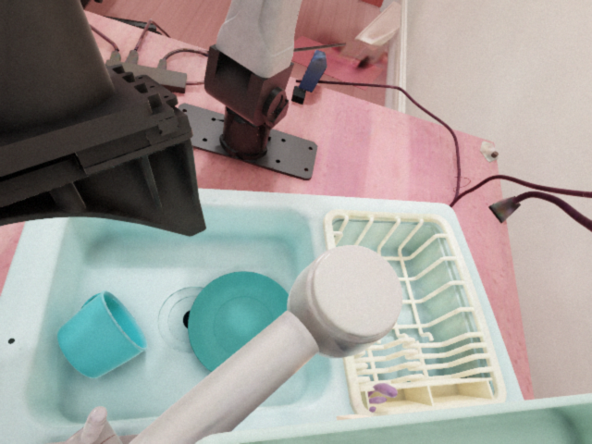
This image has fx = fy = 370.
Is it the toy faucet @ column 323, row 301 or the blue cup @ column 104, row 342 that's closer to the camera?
the toy faucet
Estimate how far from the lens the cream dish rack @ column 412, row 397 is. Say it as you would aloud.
thirty-one centimetres
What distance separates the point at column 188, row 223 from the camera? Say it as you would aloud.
twenty-four centimetres
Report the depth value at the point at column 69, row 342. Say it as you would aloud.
twenty-six centimetres
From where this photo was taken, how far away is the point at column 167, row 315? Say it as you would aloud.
thirty-three centimetres
